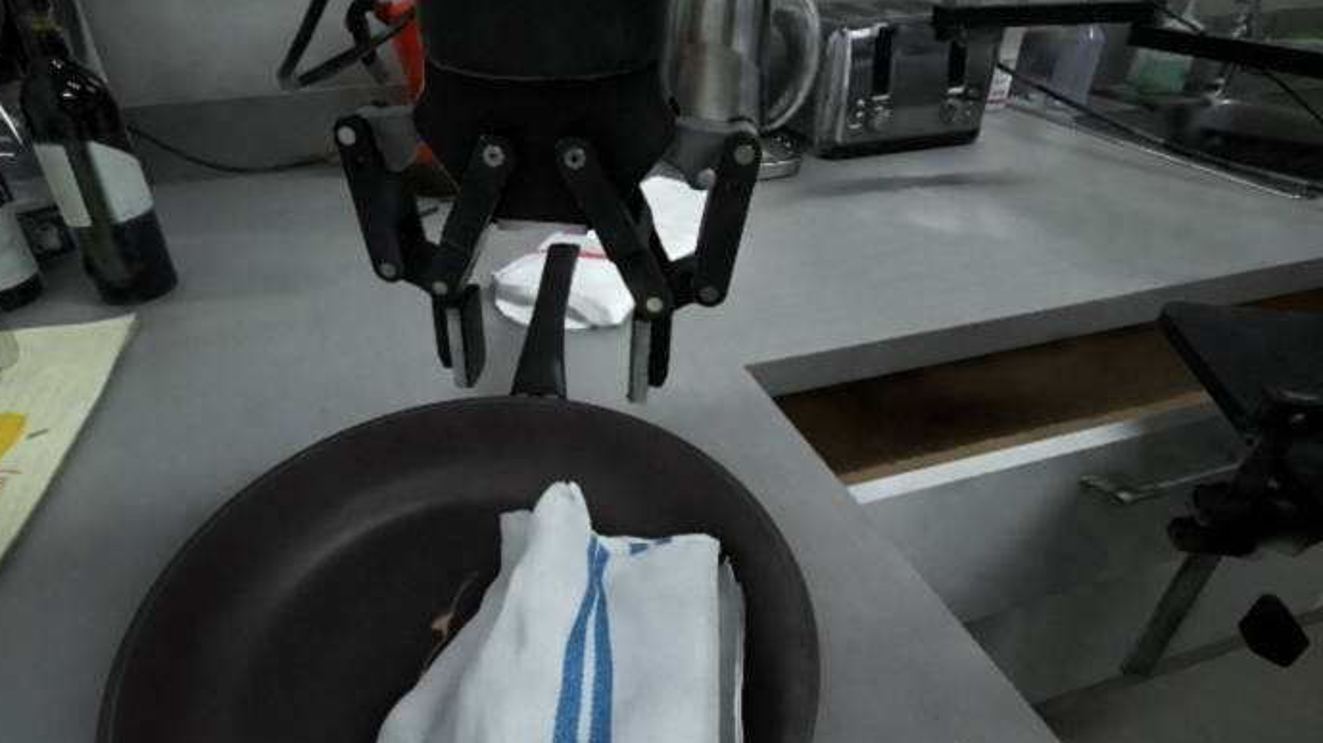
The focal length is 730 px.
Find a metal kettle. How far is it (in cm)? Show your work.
Pixel: (709, 87)
Opposite edges: (672, 40), (821, 46)
Size in the image = sqrt((821 - 672)**2 + (46 - 40)**2) = 149 px
True size ~ 19.3 cm
Depth = focal length * true size / size in the image = 730 * 19.3 / 149 = 94.6 cm
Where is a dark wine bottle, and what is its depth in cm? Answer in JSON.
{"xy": [129, 267], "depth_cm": 69.1}
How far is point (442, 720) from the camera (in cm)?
31.4
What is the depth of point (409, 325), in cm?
67.1
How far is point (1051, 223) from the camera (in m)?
0.839
